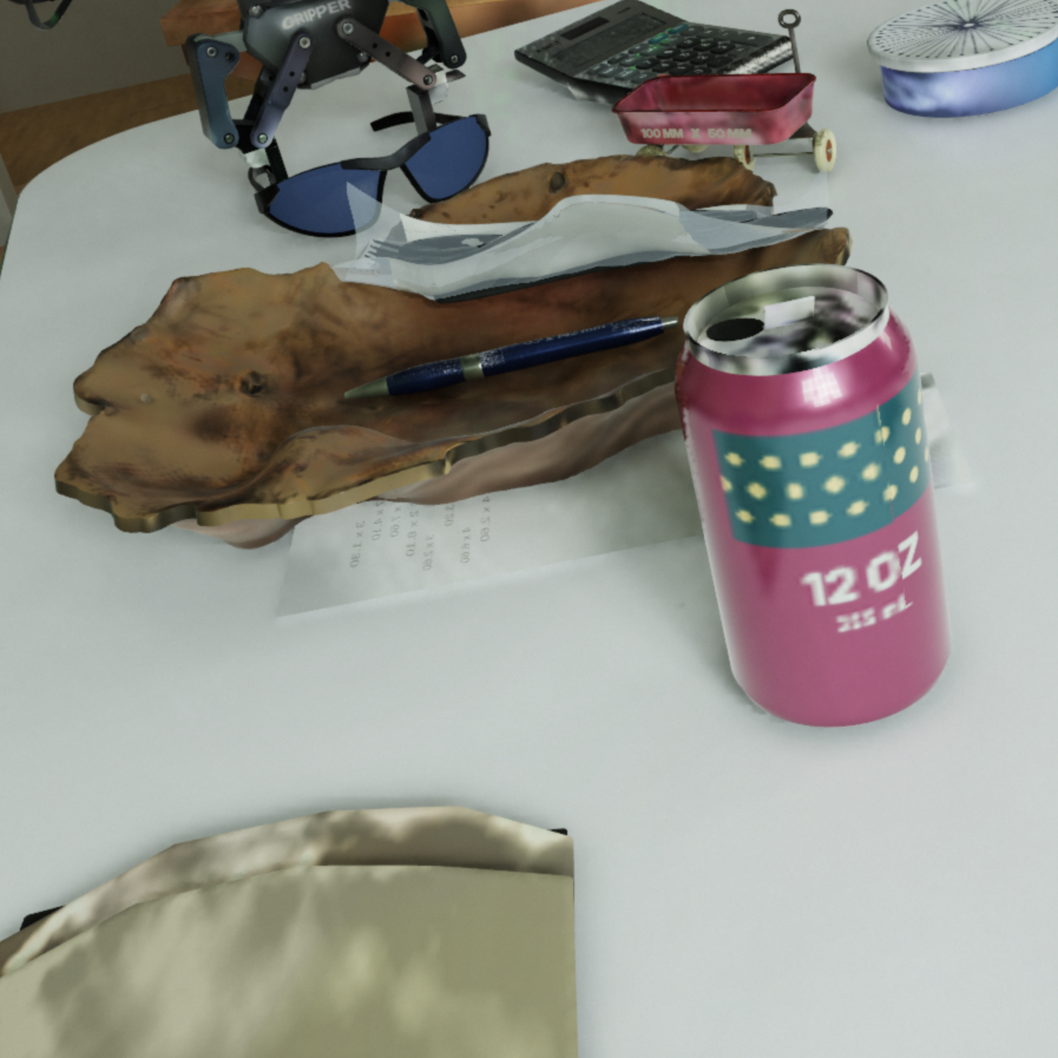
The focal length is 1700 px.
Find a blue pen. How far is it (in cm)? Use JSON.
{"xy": [474, 369], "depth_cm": 69.6}
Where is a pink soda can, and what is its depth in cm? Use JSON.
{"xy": [799, 448], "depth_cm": 43.5}
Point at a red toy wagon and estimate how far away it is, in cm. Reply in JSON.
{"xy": [746, 99], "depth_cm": 87.9}
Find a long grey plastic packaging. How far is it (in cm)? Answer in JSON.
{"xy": [406, 267], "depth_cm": 72.3}
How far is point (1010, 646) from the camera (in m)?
0.505
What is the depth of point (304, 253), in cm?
90.5
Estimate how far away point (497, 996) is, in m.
0.411
